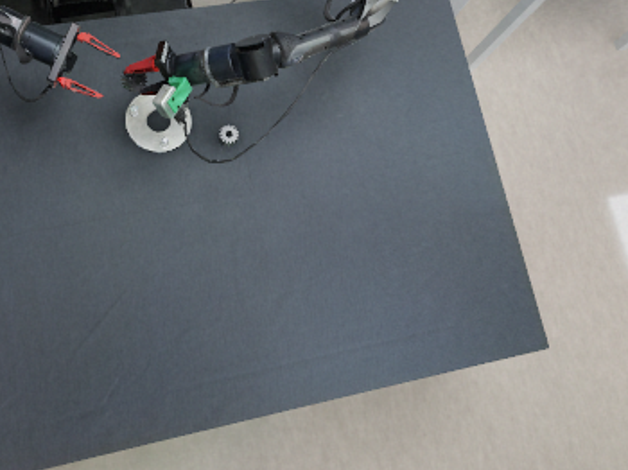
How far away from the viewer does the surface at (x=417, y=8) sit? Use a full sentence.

In camera coordinates, the surface at (x=417, y=8) has a depth of 183 centimetres.

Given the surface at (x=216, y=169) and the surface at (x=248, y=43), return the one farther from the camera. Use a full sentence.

Ranking the surface at (x=216, y=169) and the surface at (x=248, y=43) by depth, the farther comes out as the surface at (x=216, y=169).

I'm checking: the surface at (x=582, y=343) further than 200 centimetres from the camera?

Yes.

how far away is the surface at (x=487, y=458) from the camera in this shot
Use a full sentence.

Seen from the camera, the surface at (x=487, y=458) lies at a depth of 256 centimetres.

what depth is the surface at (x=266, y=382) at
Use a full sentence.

Along the camera's viewing axis, the surface at (x=266, y=382) is 154 centimetres out.

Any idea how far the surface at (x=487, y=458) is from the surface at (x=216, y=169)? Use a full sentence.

The actual distance between the surface at (x=487, y=458) and the surface at (x=216, y=169) is close to 148 centimetres.

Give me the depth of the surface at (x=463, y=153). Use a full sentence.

The depth at the surface at (x=463, y=153) is 177 centimetres.

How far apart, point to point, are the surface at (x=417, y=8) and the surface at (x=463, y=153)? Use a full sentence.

The estimated distance from the surface at (x=463, y=153) to the surface at (x=417, y=8) is 36 centimetres.

